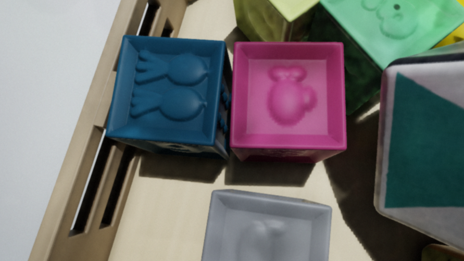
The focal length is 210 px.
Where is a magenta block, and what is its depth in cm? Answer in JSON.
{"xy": [294, 98], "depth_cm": 10.1}
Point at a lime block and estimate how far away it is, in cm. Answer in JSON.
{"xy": [270, 11], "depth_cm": 12.2}
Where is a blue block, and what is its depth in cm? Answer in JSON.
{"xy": [179, 82], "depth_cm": 10.6}
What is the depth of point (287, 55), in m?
0.11
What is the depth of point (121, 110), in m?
0.10
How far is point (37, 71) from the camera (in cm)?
17.2
